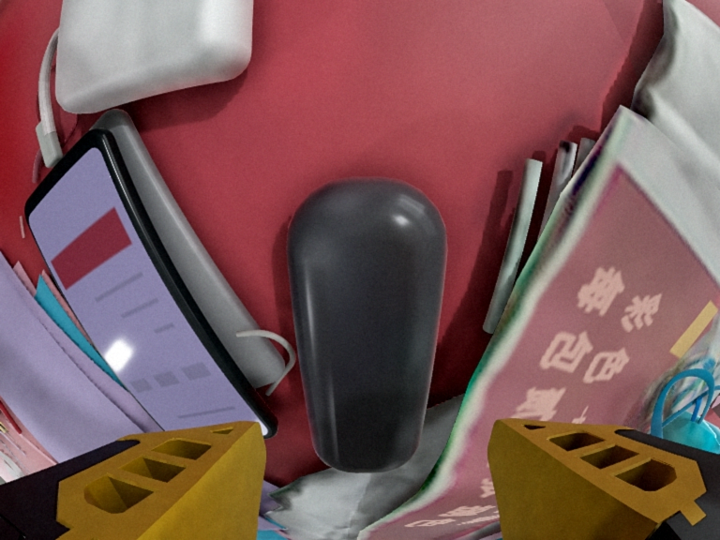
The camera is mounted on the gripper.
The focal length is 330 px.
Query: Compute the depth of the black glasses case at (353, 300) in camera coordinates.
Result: Around 92 millimetres.
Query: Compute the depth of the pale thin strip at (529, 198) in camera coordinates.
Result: Around 97 millimetres.
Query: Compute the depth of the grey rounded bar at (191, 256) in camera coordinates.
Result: Around 113 millimetres.
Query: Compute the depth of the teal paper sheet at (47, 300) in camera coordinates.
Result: Around 125 millimetres.
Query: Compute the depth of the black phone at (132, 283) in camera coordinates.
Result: Around 108 millimetres.
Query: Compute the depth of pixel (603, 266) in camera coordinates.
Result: Around 103 millimetres.
